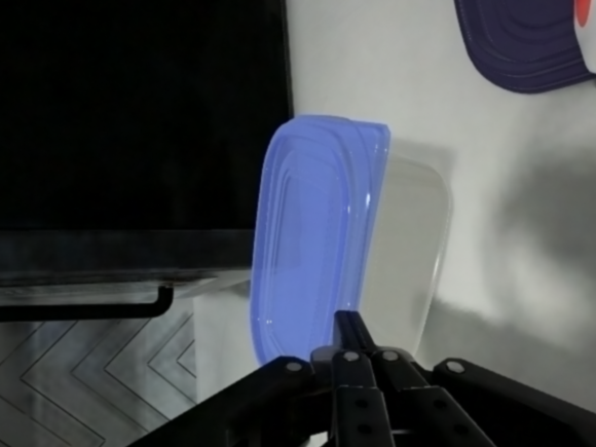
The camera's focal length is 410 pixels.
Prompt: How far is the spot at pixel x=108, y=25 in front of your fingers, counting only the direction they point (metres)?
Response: 0.220 metres

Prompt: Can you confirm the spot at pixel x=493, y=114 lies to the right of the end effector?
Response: Yes

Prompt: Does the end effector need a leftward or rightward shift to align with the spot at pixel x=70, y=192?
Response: Left

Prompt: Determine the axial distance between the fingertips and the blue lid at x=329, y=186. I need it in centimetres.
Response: 3.2 centimetres

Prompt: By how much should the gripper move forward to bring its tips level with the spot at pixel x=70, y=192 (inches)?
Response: 6.2 inches

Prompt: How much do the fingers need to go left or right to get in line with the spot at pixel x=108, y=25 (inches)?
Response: Left by 6.1 inches

